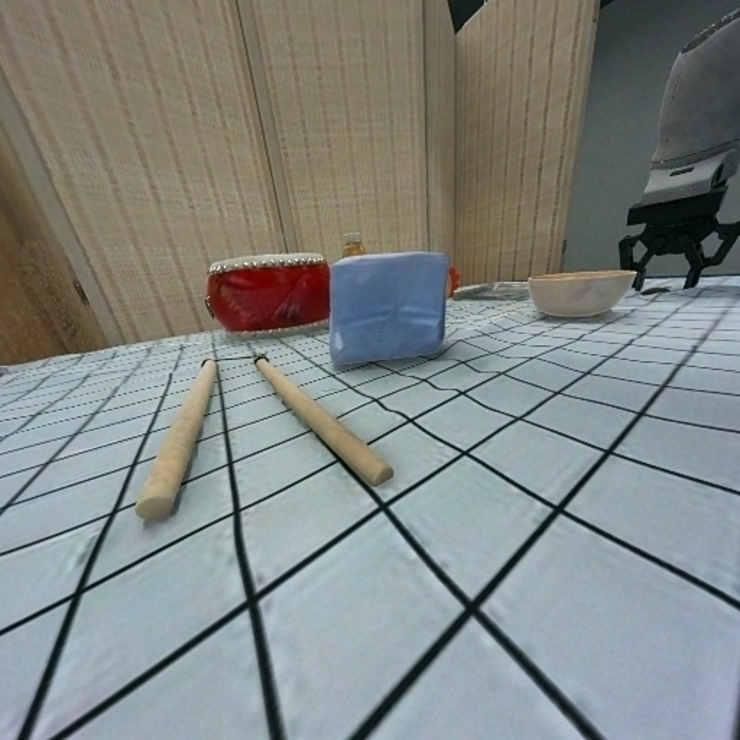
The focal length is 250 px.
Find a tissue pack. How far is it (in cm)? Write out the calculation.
Pixel: (363, 317)
Edge pixels: (331, 307), (446, 307)
Span in the image = 446 - 331 = 115 px
True span ≈ 10.9 cm
Distance from the camera = focal length × true span / span in the image = 250 × 10.9 / 115 = 23.7 cm
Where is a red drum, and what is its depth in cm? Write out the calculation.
Pixel: (260, 310)
Edge pixels: (265, 254), (272, 337)
Span in the image = √((272 - 265)² + (337 - 254)²) = 83 px
True span ≈ 12.8 cm
Distance from the camera = focal length × true span / span in the image = 250 × 12.8 / 83 = 38.6 cm
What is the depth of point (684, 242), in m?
0.41
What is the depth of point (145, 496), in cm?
9.9
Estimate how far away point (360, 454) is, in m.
0.11
